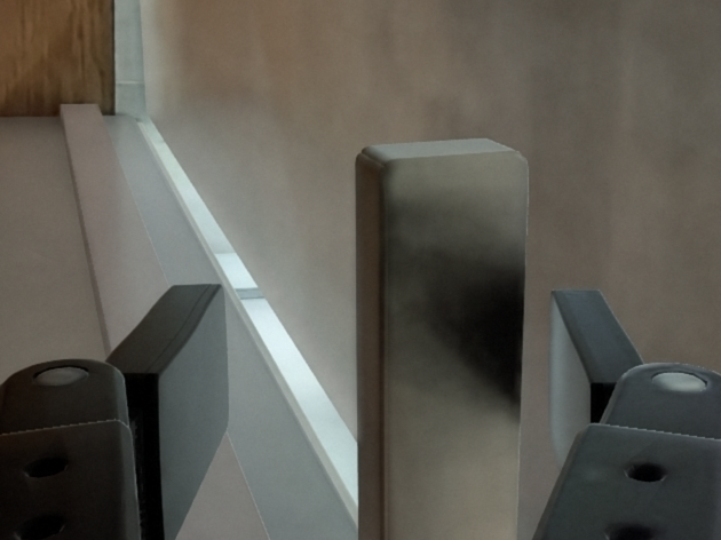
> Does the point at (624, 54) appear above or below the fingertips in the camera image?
Above.
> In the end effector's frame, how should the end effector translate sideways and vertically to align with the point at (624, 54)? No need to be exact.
4 cm to the right, 4 cm up.
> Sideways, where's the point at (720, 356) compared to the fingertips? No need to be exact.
6 cm to the right.
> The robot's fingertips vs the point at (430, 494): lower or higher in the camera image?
Higher.
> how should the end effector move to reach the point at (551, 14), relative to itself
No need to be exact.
3 cm to the right, 5 cm up, 9 cm forward.
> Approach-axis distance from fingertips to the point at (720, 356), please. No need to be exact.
Roughly 3 cm.
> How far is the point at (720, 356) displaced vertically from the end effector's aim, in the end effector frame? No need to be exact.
1 cm down.
